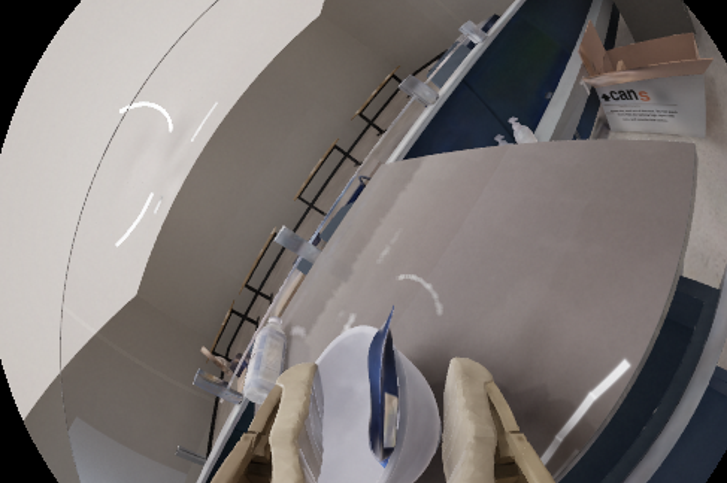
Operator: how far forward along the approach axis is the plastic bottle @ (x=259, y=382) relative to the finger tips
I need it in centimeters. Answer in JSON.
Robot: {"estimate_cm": 21.7}
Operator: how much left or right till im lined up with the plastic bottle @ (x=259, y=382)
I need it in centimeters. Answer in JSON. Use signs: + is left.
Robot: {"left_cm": 21.0}
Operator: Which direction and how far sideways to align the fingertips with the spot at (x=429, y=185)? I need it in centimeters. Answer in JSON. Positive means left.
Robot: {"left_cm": -6.8}
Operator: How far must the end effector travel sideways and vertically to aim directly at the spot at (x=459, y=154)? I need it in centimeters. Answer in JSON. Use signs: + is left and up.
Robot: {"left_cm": -10.9, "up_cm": 9.7}
